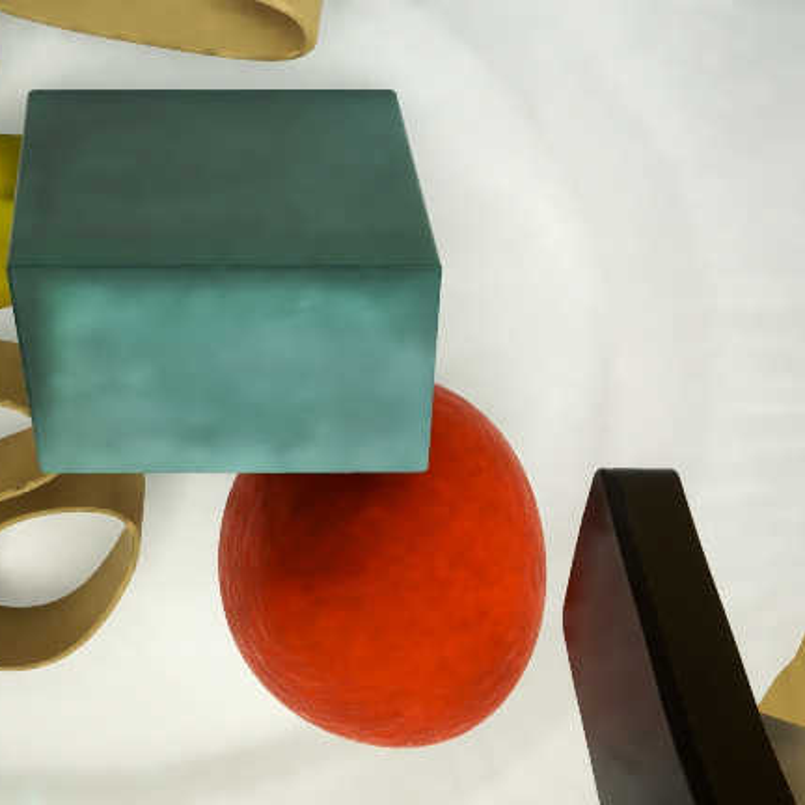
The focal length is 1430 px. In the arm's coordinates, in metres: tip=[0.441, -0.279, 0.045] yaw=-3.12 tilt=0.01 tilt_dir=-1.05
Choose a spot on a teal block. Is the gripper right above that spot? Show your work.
Teal block: at (289, 261)
Going straight down, the gripper lands at: (233, 382)
Gap right in the picture ≈ 0.005 m
Gap up in the picture ≈ 0.014 m
Picture right, in the arm's axes = (cos(yaw), sin(yaw)) = (cos(-3.12), sin(-3.12)) = (-1.000, -0.022)
Picture up, in the arm's axes = (-sin(yaw), cos(yaw)) = (0.022, -1.000)
Move = gap right · picture right + gap up · picture up = 0.005 · (-1.000, -0.022) + 0.014 · (0.022, -1.000) = (-0.005, -0.014) m
New position = tip + move = (0.441, -0.279) + (-0.005, -0.014) = (0.436, -0.293) m
Distance to move = √((-0.005)² + (-0.014)²) = 0.015 m
Lined up (within 0.02 m)? 0.015 < 0.02, so yes
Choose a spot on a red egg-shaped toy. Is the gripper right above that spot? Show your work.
Red egg-shaped toy: at (388, 556)
Going straight down, the gripper lands at: (233, 382)
Gap right in the picture ≈ 0.017 m
Gap up in the picture ≈ -0.020 m
Picture right, in the arm's axes = (cos(yaw), sin(yaw)) = (cos(-3.12), sin(-3.12)) = (-1.000, -0.022)
Picture up, in the arm's axes = (-sin(yaw), cos(yaw)) = (0.022, -1.000)
Move = gap right · picture right + gap up · picture up = 0.017 · (-1.000, -0.022) + (-0.020) · (0.022, -1.000) = (-0.017, 0.020) m
New position = tip + move = (0.441, -0.279) + (-0.017, 0.020) = (0.424, -0.259) m
Distance to move = √((-0.017)² + 0.020²) = 0.026 m
Lined up (within 0.02 m)? 0.026 ≥ 0.02, so no
